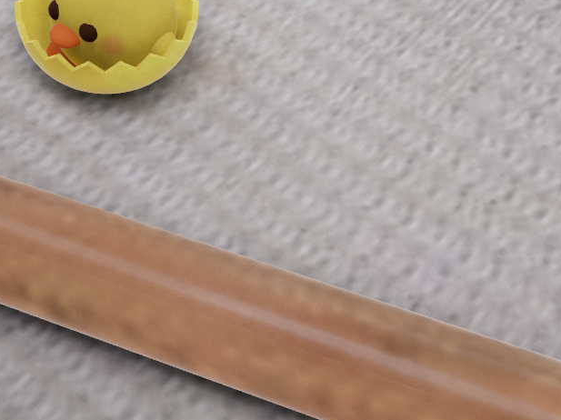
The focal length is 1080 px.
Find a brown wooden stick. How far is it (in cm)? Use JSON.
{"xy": [355, 343], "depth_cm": 20.3}
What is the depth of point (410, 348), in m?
0.201
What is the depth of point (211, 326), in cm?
20.9
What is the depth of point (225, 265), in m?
0.214
